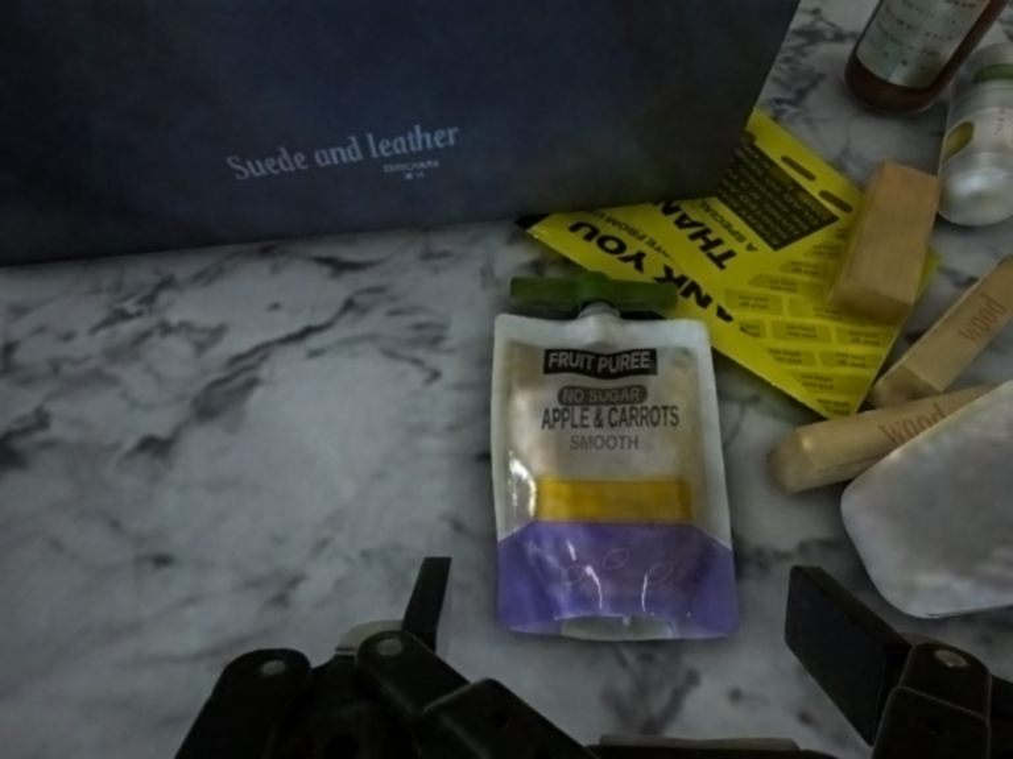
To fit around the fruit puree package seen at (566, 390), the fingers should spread 7 cm.
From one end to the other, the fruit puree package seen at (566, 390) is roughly 11 cm.
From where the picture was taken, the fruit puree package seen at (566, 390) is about 19 cm away.
